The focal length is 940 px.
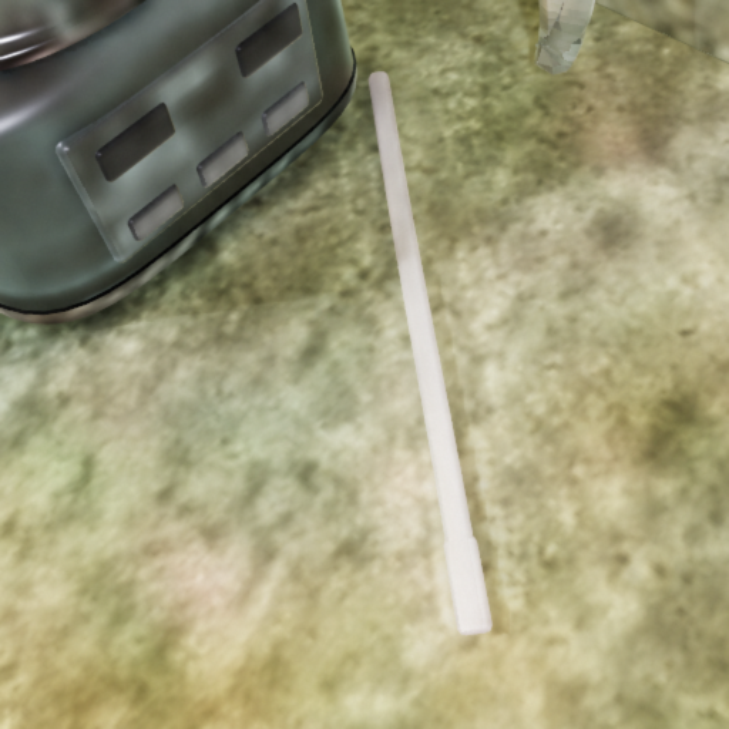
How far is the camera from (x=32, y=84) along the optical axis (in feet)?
0.788

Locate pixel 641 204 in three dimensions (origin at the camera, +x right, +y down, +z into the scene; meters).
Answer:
(0.091, -0.053, 0.309)

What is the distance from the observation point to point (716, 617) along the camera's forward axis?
240 millimetres

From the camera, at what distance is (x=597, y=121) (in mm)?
329

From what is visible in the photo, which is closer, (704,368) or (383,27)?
(704,368)

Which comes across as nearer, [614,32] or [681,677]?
[681,677]

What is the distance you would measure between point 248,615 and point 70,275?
115 mm

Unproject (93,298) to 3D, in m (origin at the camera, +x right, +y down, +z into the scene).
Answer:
(-0.085, -0.021, 0.294)

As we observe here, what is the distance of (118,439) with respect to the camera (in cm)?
28.0

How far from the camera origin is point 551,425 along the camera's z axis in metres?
0.271

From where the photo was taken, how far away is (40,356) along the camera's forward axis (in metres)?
0.297

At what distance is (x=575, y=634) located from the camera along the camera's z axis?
24.1cm

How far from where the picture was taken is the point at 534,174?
0.319m

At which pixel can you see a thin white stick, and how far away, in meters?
(420, 333), 0.284 meters

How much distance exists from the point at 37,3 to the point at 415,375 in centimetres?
14.3

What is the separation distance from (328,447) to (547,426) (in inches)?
2.51

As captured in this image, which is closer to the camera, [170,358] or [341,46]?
[170,358]

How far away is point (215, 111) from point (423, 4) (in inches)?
5.01
